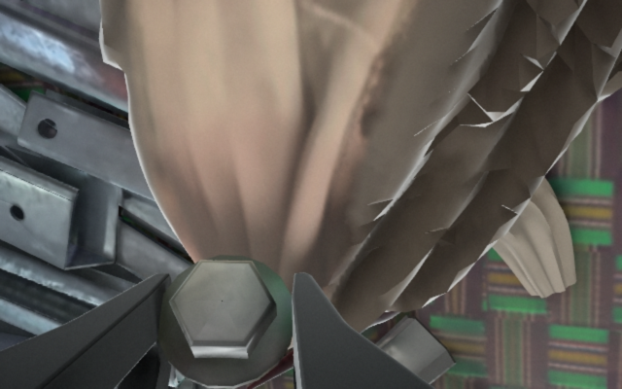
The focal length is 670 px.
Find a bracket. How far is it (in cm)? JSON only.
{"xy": [101, 154], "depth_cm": 34.4}
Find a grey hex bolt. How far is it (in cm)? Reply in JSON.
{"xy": [224, 346], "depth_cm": 11.0}
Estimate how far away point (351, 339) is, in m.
0.088
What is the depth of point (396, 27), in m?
0.135
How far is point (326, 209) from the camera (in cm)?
15.5
